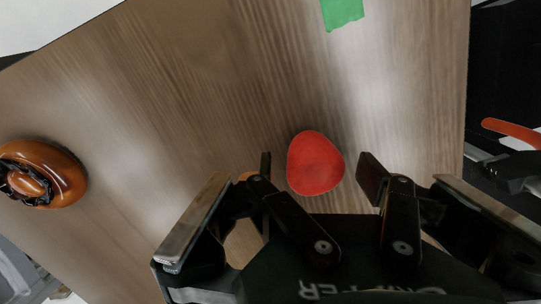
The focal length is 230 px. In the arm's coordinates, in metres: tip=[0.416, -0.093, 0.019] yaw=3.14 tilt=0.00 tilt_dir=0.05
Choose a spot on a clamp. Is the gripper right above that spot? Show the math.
Clamp: at (532, 164)
Spot straight below the gripper: (310, 153)
Offset right in the image ≈ 0.242 m
Offset up in the image ≈ -0.037 m
Image right, in the arm's axes = (cos(yaw), sin(yaw)) = (cos(3.14), sin(3.14)) = (-1.000, 0.002)
Image up, in the arm's axes = (-sin(yaw), cos(yaw)) = (-0.002, -1.000)
Move = offset right * image right + offset up * image up = 0.242 * (-1.000, 0.002) + (-0.037) * (-0.002, -1.000) = (-0.242, 0.037) m
Target = tip + move = (0.416, -0.093) + (-0.242, 0.037) = (0.174, -0.056) m
Distance to move = sqrt((-0.242)^2 + 0.037^2) = 0.245 m
Lined up (within 0.02 m)? 0.245 >= 0.02, so no
